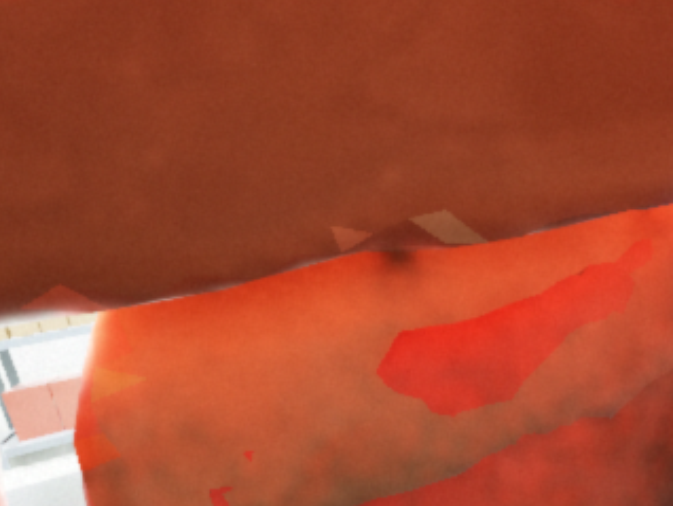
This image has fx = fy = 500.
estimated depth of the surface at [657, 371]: 9.8 cm.
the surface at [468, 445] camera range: 8.7 cm.
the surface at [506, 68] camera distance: 7.0 cm.
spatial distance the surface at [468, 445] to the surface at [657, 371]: 5.0 cm.
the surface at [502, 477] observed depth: 8.9 cm.
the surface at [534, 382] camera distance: 9.2 cm.
